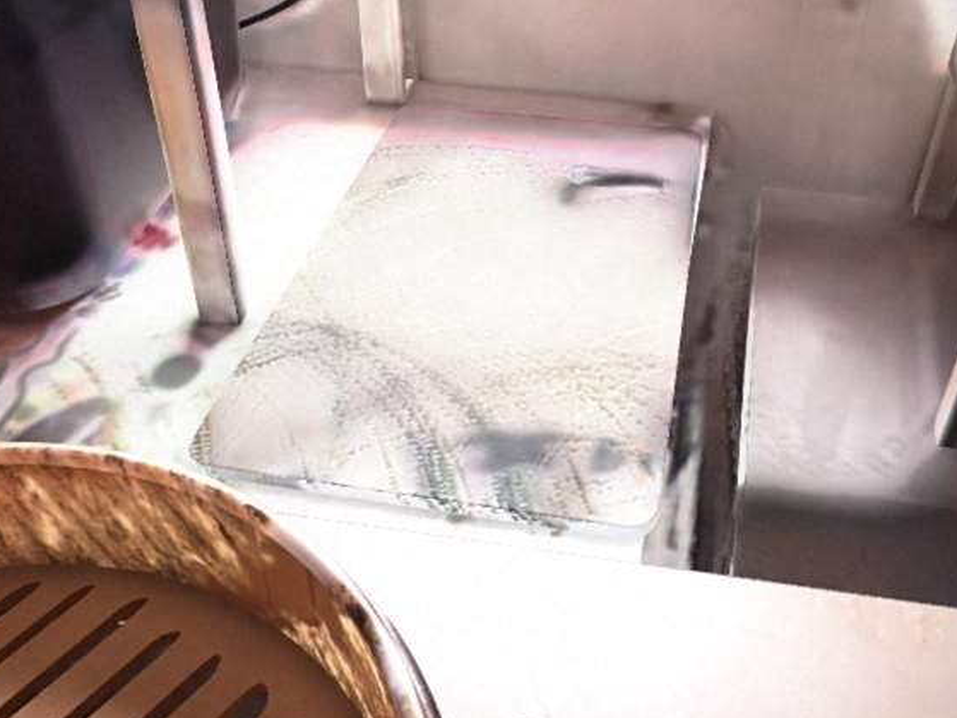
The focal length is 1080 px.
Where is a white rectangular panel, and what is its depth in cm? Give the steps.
Location: (557, 323)
Edges: (286, 289), (679, 336)
Size in pixels = sqrt((679 - 286)^2 + (336 - 289)^2) = 396 px
True size: about 23.0 cm
Depth = focal length * true size / size in pixels = 1080 * 23.0 / 396 = 62.7 cm
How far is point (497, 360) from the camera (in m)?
0.589
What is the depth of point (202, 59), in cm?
53.0
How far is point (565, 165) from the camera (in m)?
0.743
